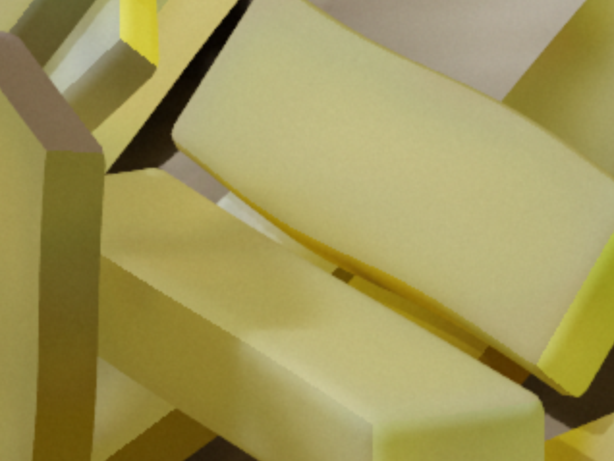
Euclidean the spot at pixel (300, 238)–the pale yellow block at (267, 361) - 0.042 m
d(the spot at pixel (460, 402), the spot at pixel (37, 189)) - 0.068 m
the pale yellow block at (267, 361) depth - 0.497 m
the spot at pixel (82, 112) depth estimate - 0.589 m
the spot at pixel (37, 189) z distance from camera - 0.522 m
estimated 3D distance, the spot at pixel (248, 220) to the spot at pixel (82, 442) - 0.043 m
distance camera to the spot at pixel (460, 402) - 0.485 m
